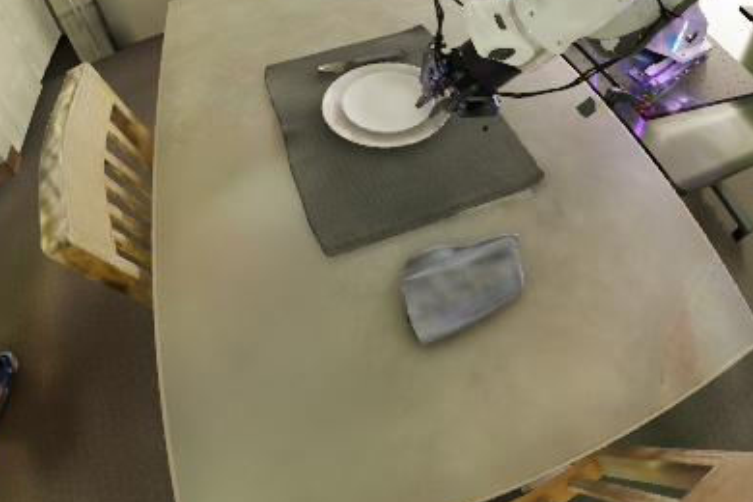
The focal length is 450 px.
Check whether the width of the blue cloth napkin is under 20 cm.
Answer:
yes
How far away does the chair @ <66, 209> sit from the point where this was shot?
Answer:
47.7 cm
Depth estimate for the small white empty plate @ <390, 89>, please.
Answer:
69.3 cm
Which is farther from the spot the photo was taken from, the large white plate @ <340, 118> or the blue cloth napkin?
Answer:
the large white plate
